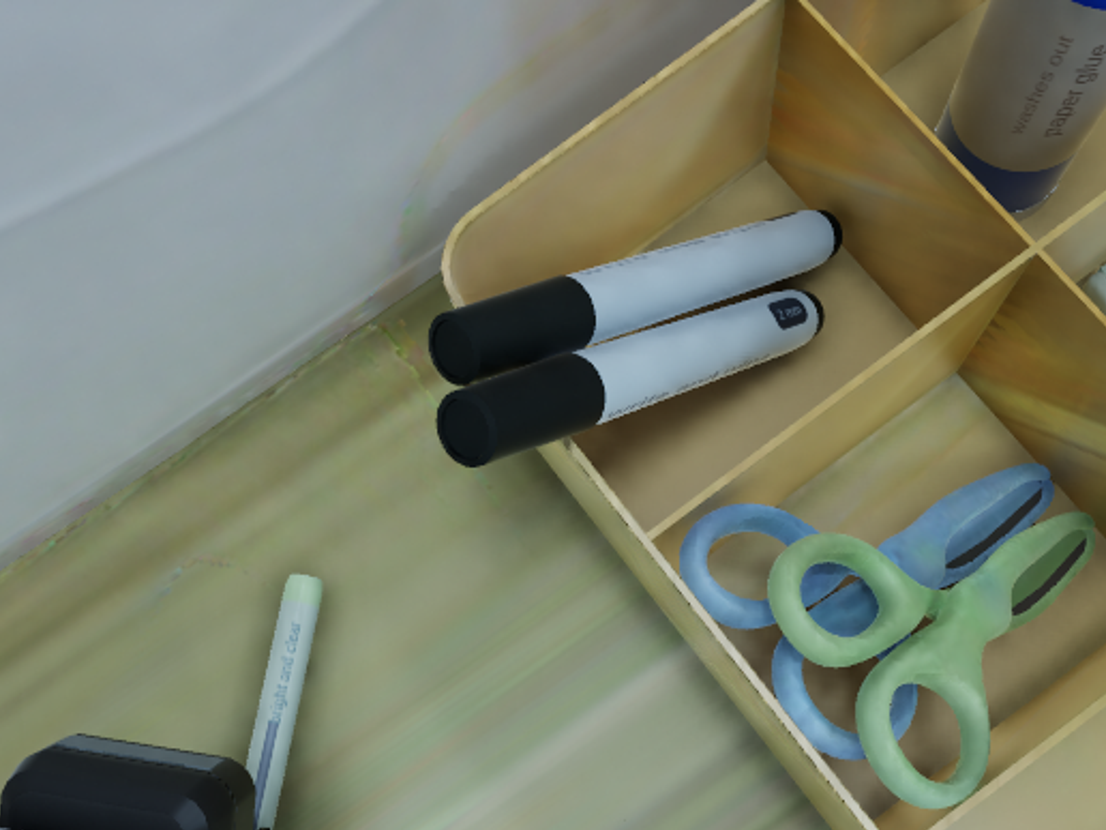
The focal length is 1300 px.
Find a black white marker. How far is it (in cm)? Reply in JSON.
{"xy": [783, 314], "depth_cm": 33.7}
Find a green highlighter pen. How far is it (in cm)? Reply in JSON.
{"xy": [299, 616], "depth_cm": 35.2}
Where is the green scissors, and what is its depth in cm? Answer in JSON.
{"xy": [1051, 547], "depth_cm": 32.3}
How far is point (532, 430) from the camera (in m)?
0.257
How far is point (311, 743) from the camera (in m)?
0.355
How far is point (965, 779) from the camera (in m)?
0.260
